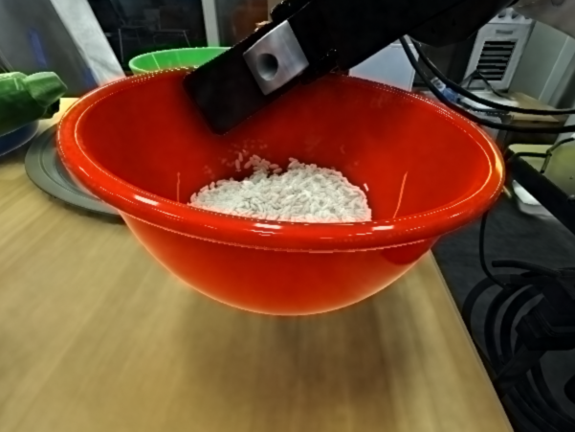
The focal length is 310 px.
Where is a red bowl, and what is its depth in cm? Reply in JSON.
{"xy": [408, 188], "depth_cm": 11.2}
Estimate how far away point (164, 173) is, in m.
0.110
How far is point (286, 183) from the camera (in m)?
0.128
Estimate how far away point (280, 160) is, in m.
0.139
